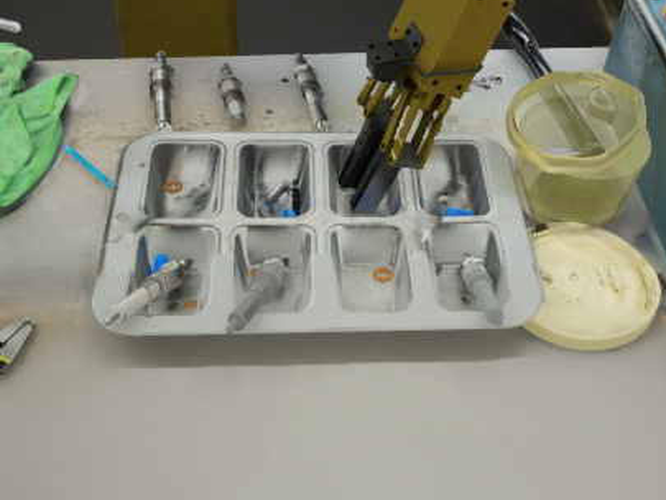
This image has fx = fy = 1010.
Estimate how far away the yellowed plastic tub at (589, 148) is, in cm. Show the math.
True span ≈ 11.7 cm
Edge pixels: (516, 159), (649, 139)
Apparent span = sqrt((649 - 516)^2 + (159 - 139)^2) = 134 px
Distance = focal length * true span / apparent span = 1010 * 11.7 / 134 = 88.2 cm
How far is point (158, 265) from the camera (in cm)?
83.1
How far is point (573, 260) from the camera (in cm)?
87.8
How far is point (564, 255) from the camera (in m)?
0.882
